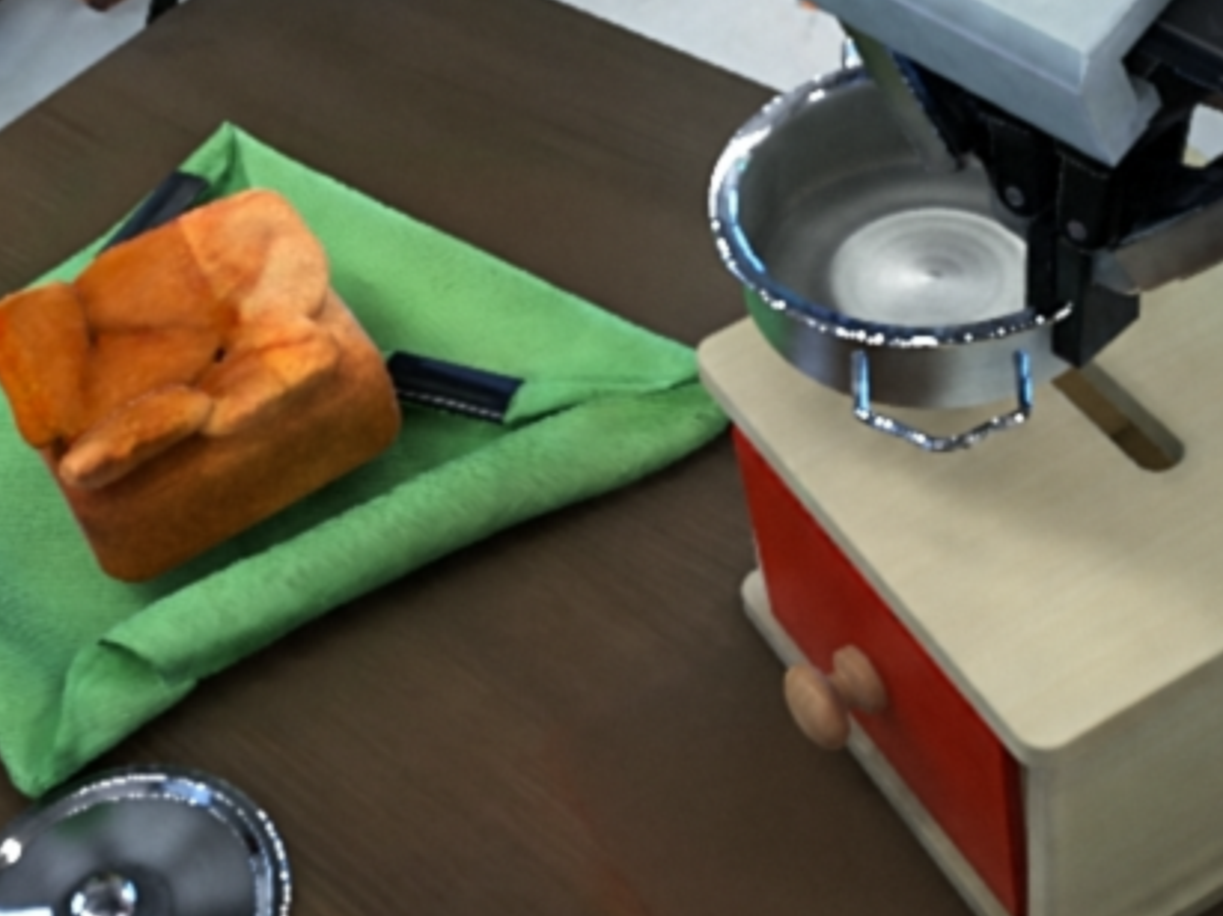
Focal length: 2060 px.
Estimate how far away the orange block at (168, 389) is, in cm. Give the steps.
True span ≈ 10.5 cm
Edges: (41, 458), (338, 298)
Span in pixels = √((338 − 41)² + (458 − 298)²) = 337 px
Distance from the camera = focal length × true span / span in pixels = 2060 × 10.5 / 337 = 64.2 cm
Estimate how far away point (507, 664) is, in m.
0.61
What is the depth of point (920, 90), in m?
0.42
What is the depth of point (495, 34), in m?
0.84
